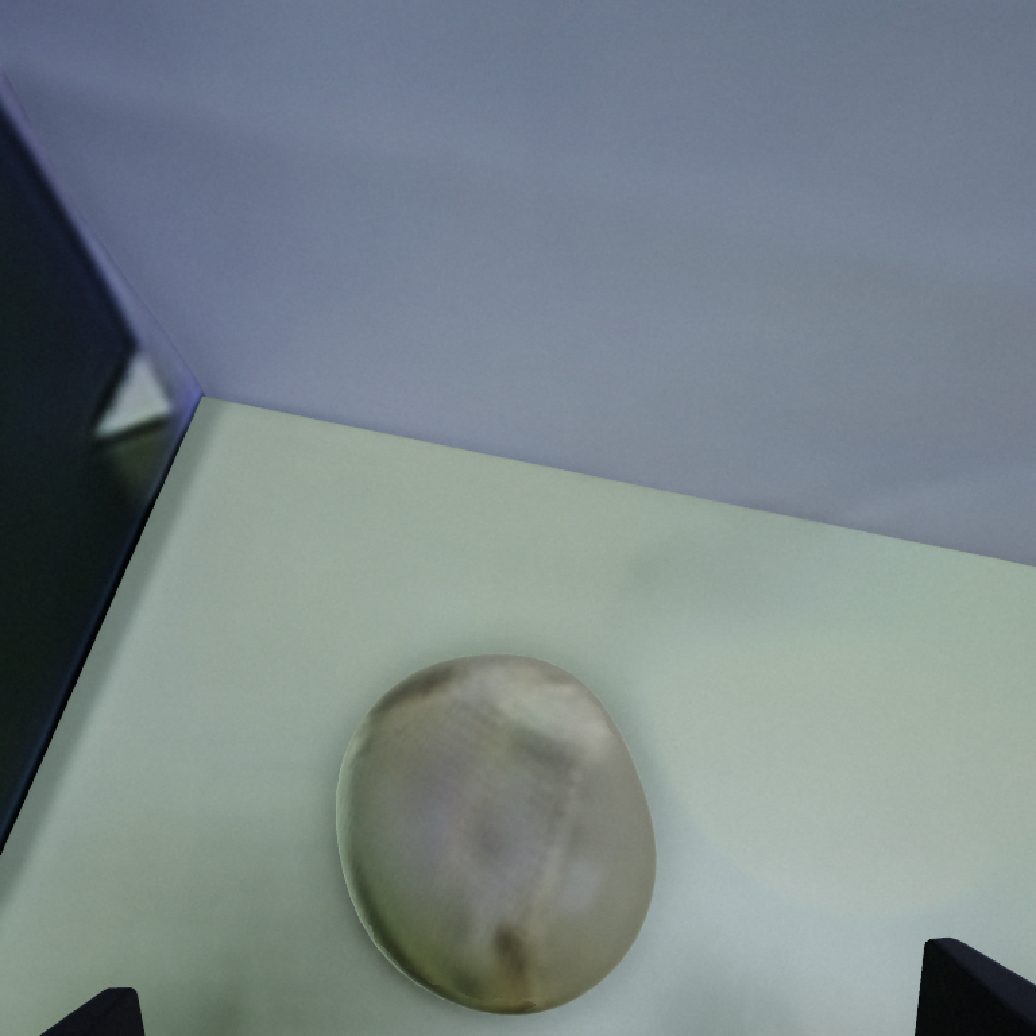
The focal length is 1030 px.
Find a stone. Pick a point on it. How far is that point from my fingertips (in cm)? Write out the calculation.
Where the fingertips would meet: at (529, 1013), depth ≈ 10.5 cm
Stone: at (529, 843), depth ≈ 14.8 cm
Ahead = object depth - fingertip depth = 14.8 - 10.5 = 4.3 cm
Right of the fingertips ≈ 0.0 cm
Down from the fingertips ≈ -0.4 cm
Total distance = √(ahead² + right² + down²) = √(4.3² + 0.0² + (-0.4)²) = 4.3 cm
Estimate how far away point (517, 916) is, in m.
0.144
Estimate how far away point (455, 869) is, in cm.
14.9
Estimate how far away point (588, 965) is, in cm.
14.3
